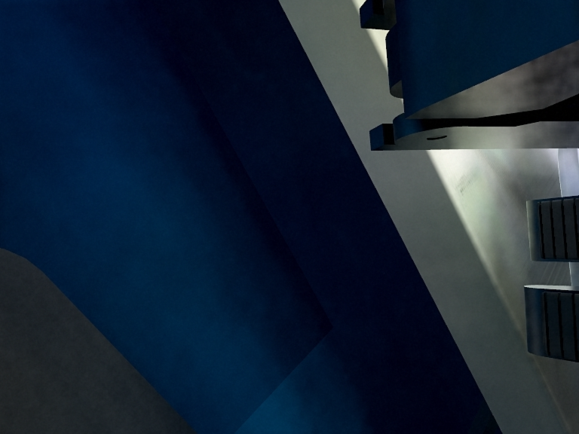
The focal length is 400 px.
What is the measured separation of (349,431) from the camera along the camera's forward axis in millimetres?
1012

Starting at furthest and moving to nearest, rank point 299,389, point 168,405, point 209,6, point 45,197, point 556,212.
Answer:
1. point 209,6
2. point 299,389
3. point 45,197
4. point 168,405
5. point 556,212

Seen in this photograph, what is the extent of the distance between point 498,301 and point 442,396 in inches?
49.76

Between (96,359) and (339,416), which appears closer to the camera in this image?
(96,359)

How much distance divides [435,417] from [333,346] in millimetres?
465

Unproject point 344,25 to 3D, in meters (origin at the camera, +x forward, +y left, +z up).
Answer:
(0.172, -0.024, 0.083)

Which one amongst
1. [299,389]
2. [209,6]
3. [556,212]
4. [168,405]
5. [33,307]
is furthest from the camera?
[209,6]

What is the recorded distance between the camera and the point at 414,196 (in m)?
0.188

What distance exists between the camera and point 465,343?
0.208m

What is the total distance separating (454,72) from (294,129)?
111.3cm

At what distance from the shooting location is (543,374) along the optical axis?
190mm

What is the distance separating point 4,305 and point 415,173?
33.8 cm

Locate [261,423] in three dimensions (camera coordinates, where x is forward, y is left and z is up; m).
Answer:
(0.874, 0.060, -0.454)

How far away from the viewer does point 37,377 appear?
329 millimetres

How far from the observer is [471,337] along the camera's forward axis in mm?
203

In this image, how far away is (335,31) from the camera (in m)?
0.176

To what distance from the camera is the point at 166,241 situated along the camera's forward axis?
836 mm

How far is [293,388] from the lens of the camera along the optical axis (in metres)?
0.942

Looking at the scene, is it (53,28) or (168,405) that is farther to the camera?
(53,28)

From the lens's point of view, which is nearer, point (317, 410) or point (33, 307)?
point (33, 307)

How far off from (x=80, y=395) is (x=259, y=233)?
656 mm

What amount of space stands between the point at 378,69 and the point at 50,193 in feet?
2.396

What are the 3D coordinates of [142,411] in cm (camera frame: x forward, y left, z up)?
(37.1, 13.6, -18.1)
